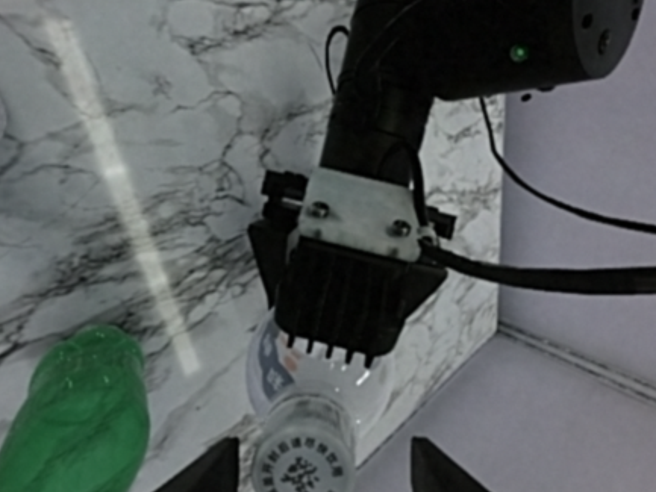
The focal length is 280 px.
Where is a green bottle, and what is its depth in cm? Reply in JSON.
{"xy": [52, 489], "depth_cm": 11.7}
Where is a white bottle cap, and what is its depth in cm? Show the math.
Position in the image: (297, 445)
Opposite edges: (251, 459), (355, 459)
Size in pixels = 355 - 251 = 104 px
Real size: about 2.8 cm
Depth = focal length * real size / size in pixels = 280 * 2.8 / 104 = 7.5 cm
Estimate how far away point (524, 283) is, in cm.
5.1
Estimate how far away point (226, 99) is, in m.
0.249
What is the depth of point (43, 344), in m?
0.204
